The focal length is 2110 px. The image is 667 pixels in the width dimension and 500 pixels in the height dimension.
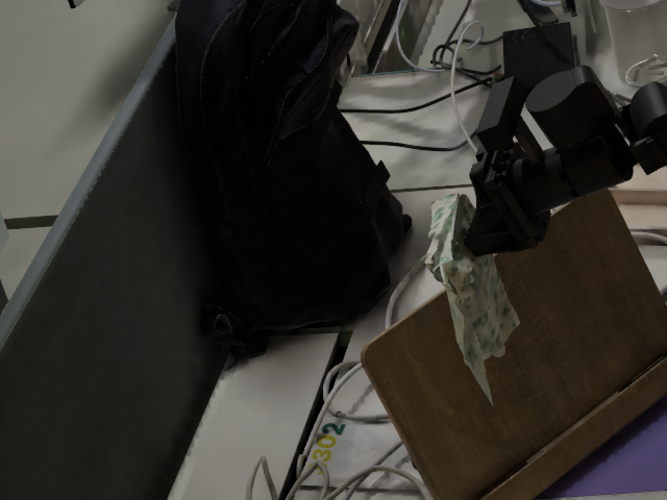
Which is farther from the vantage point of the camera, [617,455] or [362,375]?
[362,375]

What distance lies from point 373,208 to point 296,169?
157 millimetres

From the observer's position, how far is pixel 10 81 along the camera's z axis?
146.39 inches

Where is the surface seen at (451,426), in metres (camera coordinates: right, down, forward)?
(0.135, 0.202, 2.404)

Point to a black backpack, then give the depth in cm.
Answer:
(272, 225), 277.2 cm

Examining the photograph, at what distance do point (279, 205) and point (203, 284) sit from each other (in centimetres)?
16.0

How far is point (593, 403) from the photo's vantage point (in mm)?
2502

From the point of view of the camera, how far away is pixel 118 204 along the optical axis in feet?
8.436

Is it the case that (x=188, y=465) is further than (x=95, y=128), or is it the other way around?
(x=95, y=128)

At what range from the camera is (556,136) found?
200.8 cm

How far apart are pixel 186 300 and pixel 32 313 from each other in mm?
459

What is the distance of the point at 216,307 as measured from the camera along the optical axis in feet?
9.273

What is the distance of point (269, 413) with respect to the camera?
107.17 inches

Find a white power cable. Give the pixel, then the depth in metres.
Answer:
[366,471], 2.508 metres

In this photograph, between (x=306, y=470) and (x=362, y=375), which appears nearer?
(x=306, y=470)

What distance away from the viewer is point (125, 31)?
3778 millimetres

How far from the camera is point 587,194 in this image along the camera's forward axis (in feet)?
6.730

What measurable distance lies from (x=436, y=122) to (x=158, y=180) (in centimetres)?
67.6

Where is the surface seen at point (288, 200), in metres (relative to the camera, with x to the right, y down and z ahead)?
(-0.060, -0.065, 2.778)
